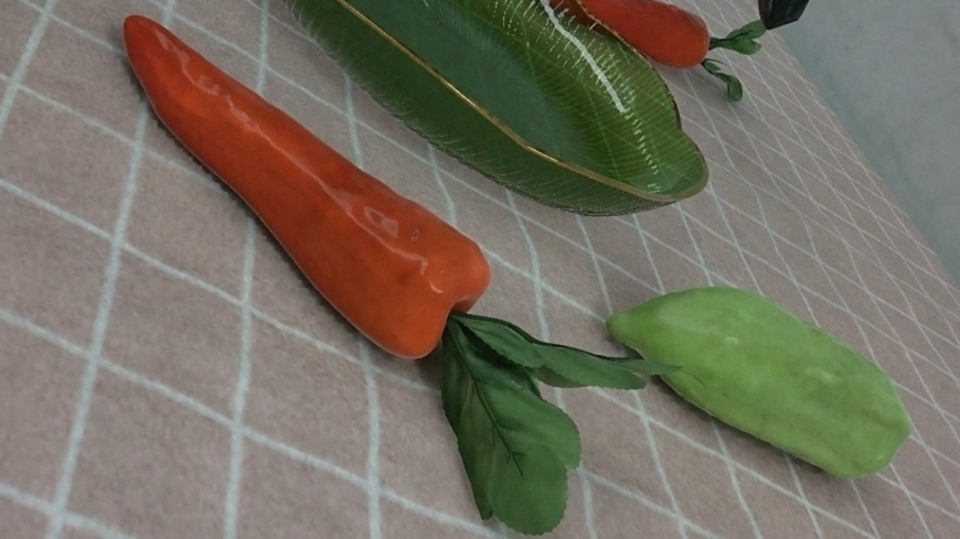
Operator: How wide should I open the fingers to get around the light green cucumber at (756, 373)?
a) 18.3 centimeters
b) 9.2 centimeters
c) 4.7 centimeters
d) 2.4 centimeters
Robot: c) 4.7 centimeters
Operator: The light green cucumber at (756, 373) to the green plate at (460, 31), how far?
a) 14.4 centimeters
b) 24.1 centimeters
Robot: b) 24.1 centimeters
Operator: Give me the depth of the orange carrot at (301, 178).
a) 37.9 centimeters
b) 59.0 centimeters
Robot: a) 37.9 centimeters
